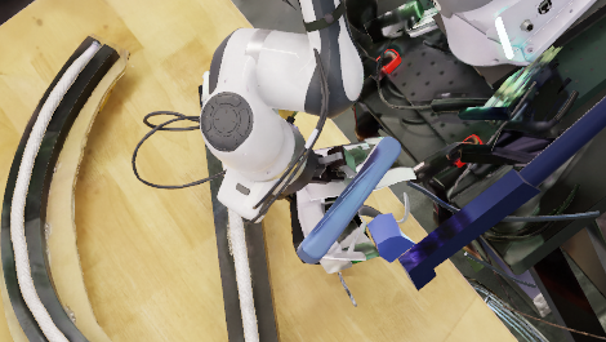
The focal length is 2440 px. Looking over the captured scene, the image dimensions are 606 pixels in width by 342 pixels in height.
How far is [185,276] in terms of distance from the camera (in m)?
3.395

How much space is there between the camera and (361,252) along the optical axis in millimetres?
3164

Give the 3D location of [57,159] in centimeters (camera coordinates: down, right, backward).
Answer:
(-1.7, -35.8, -354.6)

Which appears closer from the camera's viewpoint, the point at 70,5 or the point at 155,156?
the point at 155,156

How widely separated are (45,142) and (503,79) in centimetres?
69.4

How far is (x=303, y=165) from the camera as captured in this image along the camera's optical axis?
3050 mm

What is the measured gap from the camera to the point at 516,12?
10.763ft

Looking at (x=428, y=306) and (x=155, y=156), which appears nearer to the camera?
(x=428, y=306)

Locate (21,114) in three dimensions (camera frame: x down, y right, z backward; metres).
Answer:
(-0.087, -0.430, -3.711)

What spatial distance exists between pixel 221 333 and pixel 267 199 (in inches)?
13.43

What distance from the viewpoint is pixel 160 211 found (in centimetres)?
348.5

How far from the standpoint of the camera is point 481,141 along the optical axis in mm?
3311

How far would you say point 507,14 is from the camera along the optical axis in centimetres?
327.3

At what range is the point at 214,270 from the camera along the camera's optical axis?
338.2 cm

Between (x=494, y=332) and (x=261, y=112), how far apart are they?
18.19 inches

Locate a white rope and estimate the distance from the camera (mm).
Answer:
(243, 257), 3280 mm

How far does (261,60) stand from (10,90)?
0.895m

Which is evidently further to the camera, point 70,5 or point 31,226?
point 70,5
